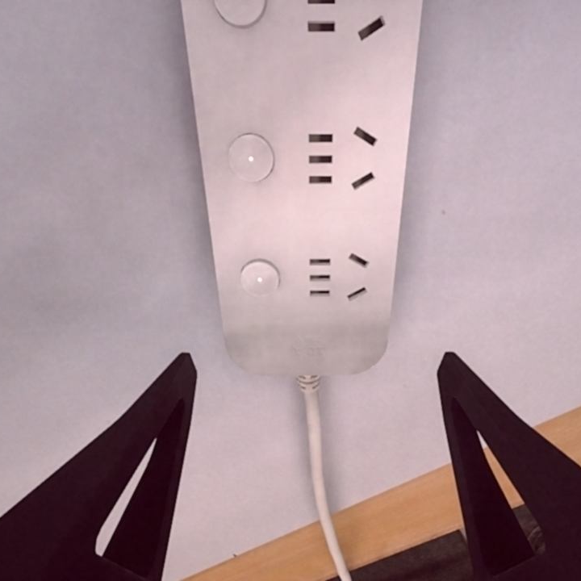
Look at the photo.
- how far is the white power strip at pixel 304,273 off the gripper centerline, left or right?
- The left/right gap between the gripper fingers and the white power strip at pixel 304,273 measures 0.5 centimetres to the left.
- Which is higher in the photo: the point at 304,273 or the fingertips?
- In the photo, the point at 304,273 appears higher than the fingertips.
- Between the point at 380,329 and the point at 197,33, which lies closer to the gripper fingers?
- Between the point at 380,329 and the point at 197,33, the closer to the fingers is the point at 380,329.
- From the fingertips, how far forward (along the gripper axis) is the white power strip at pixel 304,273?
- The remaining forward travel before the fingers are even with the white power strip at pixel 304,273 is 2.5 centimetres.
